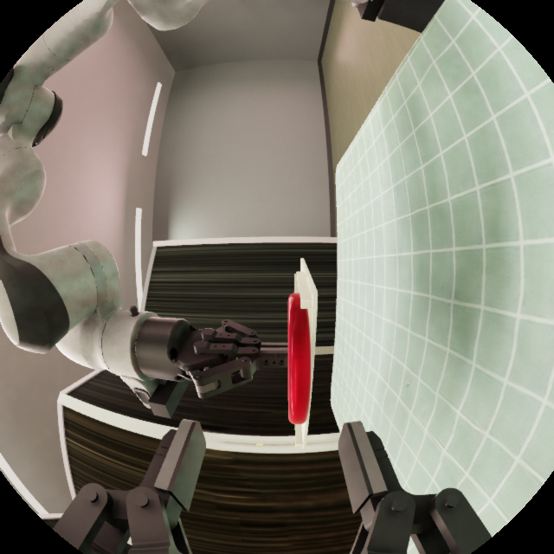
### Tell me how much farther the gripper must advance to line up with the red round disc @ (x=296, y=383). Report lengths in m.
0.035 meters.

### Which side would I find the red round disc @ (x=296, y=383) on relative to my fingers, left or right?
Right.

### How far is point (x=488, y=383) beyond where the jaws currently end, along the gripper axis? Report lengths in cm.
2.4 centimeters.

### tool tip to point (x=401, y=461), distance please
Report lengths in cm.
26.8 centimeters.

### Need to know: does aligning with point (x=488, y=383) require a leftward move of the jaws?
Nope.

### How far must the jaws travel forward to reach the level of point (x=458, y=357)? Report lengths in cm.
6.9 centimeters.

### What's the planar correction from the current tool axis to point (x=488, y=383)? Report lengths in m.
0.163 meters to the right, then 0.016 meters down.

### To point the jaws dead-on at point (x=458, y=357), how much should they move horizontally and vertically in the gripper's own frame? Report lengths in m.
0.164 meters to the right, then 0.019 meters down.

